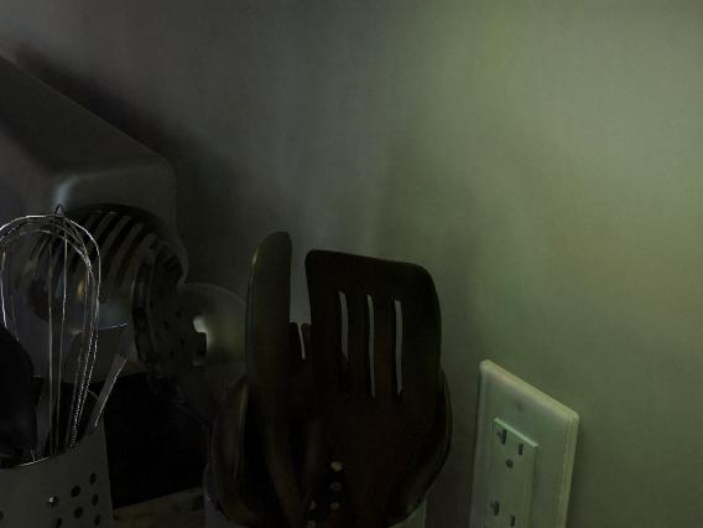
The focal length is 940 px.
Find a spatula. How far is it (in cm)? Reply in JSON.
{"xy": [364, 422], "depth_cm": 49.4}
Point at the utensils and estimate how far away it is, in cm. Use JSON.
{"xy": [265, 336], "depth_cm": 47.8}
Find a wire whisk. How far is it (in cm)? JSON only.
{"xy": [93, 319], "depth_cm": 59.6}
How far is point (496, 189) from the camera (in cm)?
45.3
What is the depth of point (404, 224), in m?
0.53
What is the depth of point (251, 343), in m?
0.45
